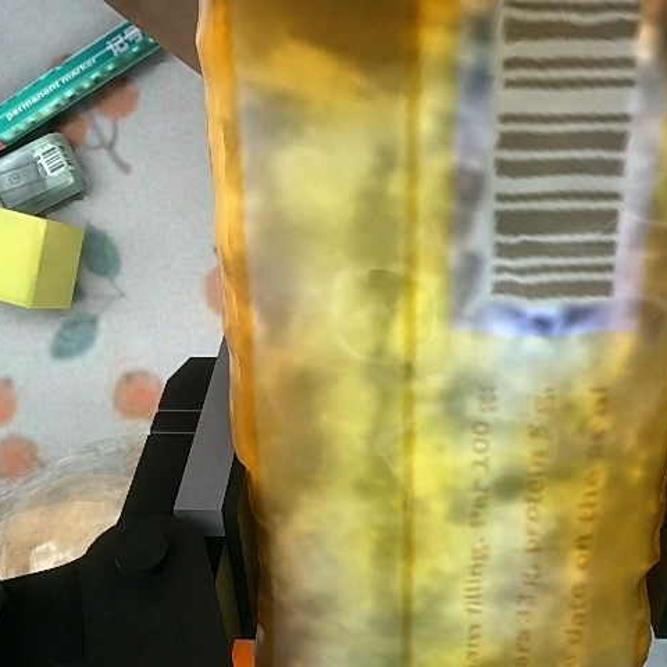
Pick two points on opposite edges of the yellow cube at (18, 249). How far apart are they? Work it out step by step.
True size ≈ 3.5 cm
Edges: (5, 302), (27, 214)
Apparent size = √((27 − 5)² + (302 − 214)²) = 91 px
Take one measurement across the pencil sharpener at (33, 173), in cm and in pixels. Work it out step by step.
True size ≈ 2.6 cm
Edges: (20, 147), (49, 205)
Apparent size = √((49 − 20)² + (205 − 147)²) = 65 px
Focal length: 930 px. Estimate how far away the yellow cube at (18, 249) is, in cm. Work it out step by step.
Depth = focal length × true size ÷ apparent size = 930 × 3.5 ÷ 91 = 35.8 cm
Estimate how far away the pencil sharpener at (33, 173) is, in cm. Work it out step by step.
Depth = focal length × true size ÷ apparent size = 930 × 2.6 ÷ 65 = 37.2 cm
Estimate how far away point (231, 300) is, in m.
0.09
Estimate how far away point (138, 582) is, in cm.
8.8
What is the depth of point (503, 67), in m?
0.08
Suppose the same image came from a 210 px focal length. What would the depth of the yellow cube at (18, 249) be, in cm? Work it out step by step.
Depth = focal length × true size ÷ apparent size = 210 × 3.5 ÷ 91 = 8.1 cm
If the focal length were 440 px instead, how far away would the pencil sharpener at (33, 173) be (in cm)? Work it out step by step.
Depth = focal length × true size ÷ apparent size = 440 × 2.6 ÷ 65 = 17.6 cm
